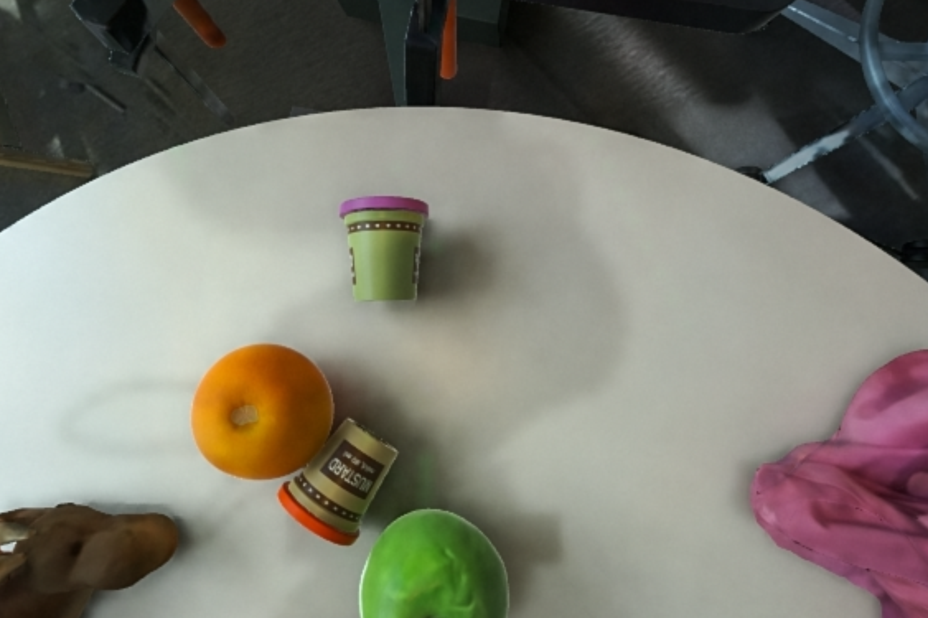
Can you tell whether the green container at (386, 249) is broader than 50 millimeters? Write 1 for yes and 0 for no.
0

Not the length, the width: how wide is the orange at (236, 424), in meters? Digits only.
0.07

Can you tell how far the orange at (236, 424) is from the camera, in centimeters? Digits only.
21

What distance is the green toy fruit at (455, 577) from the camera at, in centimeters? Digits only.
20

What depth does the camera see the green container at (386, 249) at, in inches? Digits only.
9

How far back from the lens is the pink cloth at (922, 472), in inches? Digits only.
9

